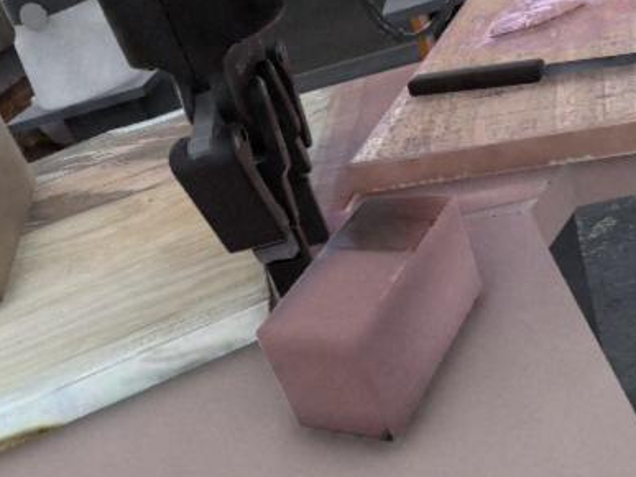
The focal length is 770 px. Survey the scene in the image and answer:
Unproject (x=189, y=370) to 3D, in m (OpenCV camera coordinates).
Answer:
(-0.060, 0.063, 0.369)

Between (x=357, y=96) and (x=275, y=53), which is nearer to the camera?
(x=275, y=53)

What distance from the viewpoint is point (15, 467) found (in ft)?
1.15

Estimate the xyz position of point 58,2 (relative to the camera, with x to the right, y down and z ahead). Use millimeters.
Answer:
(-306, -279, 923)

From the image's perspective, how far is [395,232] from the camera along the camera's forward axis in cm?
30.8

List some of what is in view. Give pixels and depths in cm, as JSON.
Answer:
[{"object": "pinkish block", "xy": [375, 293], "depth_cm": 27.6}, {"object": "knife", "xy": [538, 64], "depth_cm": 47.4}, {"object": "wooden board", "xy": [390, 157], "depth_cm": 45.6}]

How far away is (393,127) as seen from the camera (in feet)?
1.62

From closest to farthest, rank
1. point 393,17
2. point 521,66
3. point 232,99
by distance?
point 232,99
point 521,66
point 393,17

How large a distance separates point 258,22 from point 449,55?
304mm

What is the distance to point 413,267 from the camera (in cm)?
29.0

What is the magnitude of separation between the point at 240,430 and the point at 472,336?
0.10 m

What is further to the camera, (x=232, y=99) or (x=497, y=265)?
(x=497, y=265)

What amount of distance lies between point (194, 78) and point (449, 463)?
0.581 ft

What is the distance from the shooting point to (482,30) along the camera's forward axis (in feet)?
2.00

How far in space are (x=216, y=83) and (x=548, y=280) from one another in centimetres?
16.4

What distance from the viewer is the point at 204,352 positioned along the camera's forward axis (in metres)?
0.37

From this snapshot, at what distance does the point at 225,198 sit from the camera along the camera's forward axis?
1.015ft

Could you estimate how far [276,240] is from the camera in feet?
1.08
